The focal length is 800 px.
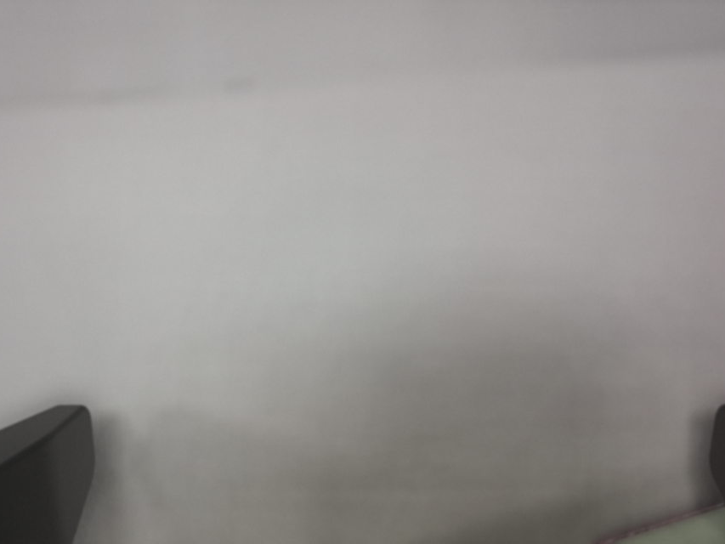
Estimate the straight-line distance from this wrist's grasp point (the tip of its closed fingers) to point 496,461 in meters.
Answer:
0.018

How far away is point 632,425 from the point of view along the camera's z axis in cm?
12.1

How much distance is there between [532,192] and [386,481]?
0.162 ft

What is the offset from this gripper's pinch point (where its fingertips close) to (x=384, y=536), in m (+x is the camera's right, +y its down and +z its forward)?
(-0.003, 0.016, 0.008)

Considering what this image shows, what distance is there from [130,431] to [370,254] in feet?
0.147

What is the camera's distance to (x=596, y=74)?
0.125 metres

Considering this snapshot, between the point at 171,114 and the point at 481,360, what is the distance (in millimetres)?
61

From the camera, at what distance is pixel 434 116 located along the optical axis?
124 millimetres

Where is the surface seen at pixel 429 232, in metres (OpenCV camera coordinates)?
(0.010, -0.006, 0.122)

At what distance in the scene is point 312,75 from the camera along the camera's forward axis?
0.124 meters

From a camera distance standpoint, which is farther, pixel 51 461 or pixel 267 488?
pixel 267 488

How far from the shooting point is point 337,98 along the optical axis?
124 mm

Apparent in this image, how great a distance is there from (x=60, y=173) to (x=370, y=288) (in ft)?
0.166

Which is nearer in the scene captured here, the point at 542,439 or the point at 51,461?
the point at 51,461

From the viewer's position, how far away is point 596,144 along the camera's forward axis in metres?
0.124

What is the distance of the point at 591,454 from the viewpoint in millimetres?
120

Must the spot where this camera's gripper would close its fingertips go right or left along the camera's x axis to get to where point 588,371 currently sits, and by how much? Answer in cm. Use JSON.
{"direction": "right", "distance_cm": 2.8}

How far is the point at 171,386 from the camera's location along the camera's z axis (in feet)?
0.392

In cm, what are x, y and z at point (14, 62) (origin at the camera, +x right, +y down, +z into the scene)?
(-5.4, -3.2, 12.3)

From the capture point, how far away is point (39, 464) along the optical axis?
91 millimetres

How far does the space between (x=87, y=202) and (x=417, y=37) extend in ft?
0.187

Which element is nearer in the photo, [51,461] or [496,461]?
[51,461]

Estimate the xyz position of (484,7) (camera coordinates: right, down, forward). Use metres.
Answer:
(0.019, -0.042, 0.125)
